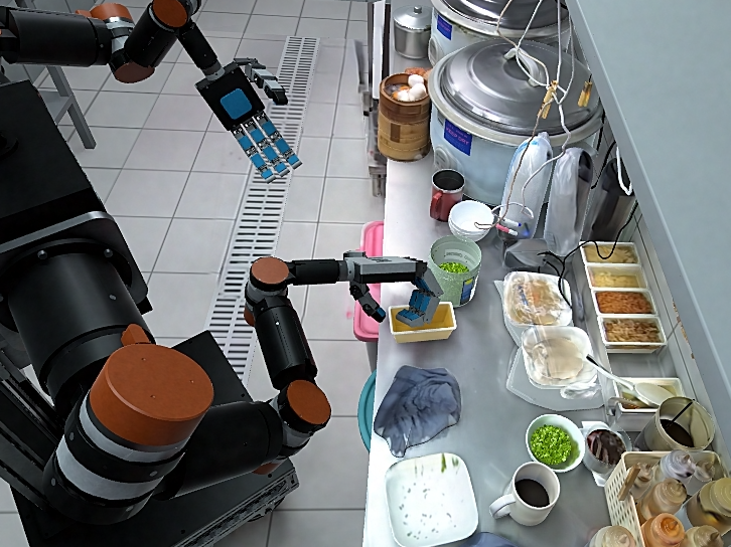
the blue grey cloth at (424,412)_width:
7.7 in
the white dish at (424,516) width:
5.9 in
